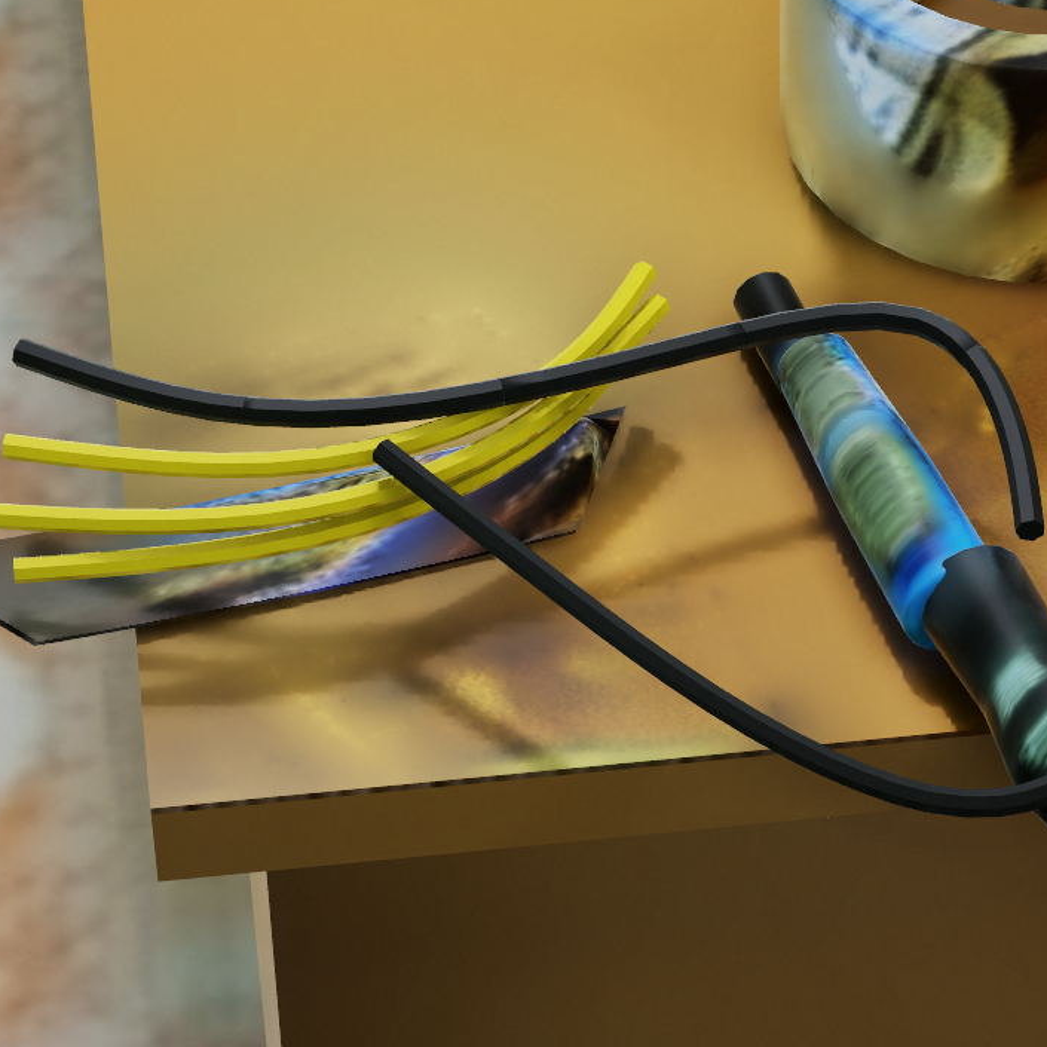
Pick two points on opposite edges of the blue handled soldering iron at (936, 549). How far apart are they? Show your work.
Real size ≈ 1.8 cm
Edges: (882, 589), (971, 524)
Size in pixels = √((971 − 882)² + (589 − 524)²) = 110 px
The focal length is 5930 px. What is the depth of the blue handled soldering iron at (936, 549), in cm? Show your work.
Depth = focal length × real size ÷ size in pixels = 5930 × 1.8 ÷ 110 = 97.0 cm
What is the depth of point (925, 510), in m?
0.990
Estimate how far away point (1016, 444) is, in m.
0.983
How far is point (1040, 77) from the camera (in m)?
1.022
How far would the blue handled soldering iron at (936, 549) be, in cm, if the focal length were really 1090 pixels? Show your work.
Depth = focal length × real size ÷ size in pixels = 1090 × 1.8 ÷ 110 = 17.8 cm
